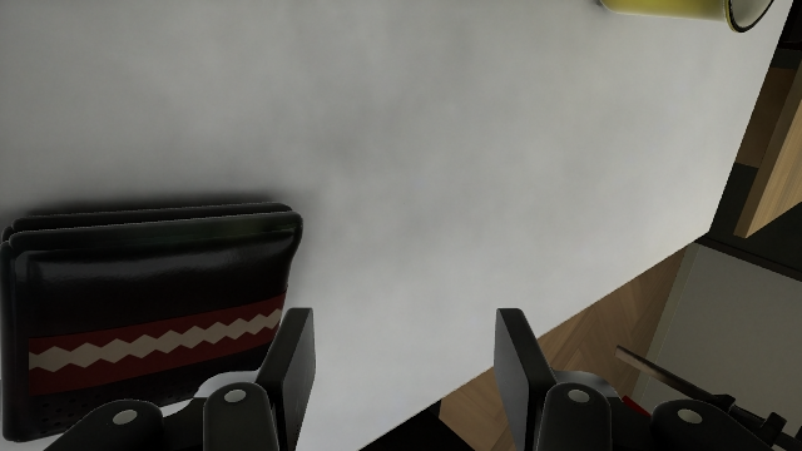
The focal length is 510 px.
Side of the surface at [297, 0] with respect to the end effector: left or right? Reply in plain English. -> I'm going with left.
Side of the surface at [231, 271] with respect to the end effector: left or right? Reply in plain English. -> I'm going with left.
Side of the surface at [450, 381] with respect to the end effector: left or right? Reply in plain English. -> I'm going with right.
How far ahead, along the approach direction, is the surface at [231, 271] from the gripper fingers? Reply in plain English. -> Around 5.3 cm forward.
